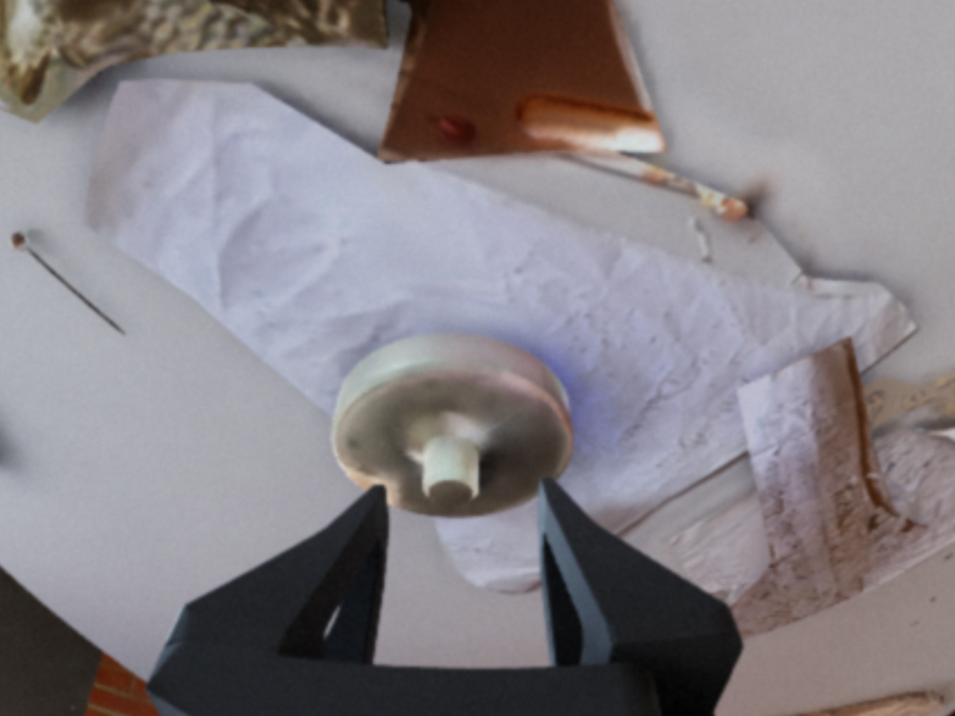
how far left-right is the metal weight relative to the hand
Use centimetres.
Left: 0.1 centimetres.

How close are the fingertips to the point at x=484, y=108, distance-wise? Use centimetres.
Roughly 9.5 centimetres.

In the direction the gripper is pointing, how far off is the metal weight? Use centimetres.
Roughly 1.7 centimetres.

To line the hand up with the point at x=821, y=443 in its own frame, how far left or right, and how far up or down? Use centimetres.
Right: 12.2 centimetres / down: 1.6 centimetres.

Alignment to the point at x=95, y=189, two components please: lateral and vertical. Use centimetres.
Left: 9.2 centimetres / up: 7.9 centimetres.

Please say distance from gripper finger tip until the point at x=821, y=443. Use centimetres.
Roughly 12.9 centimetres.

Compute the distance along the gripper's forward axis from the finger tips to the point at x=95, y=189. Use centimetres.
Roughly 1.2 centimetres.

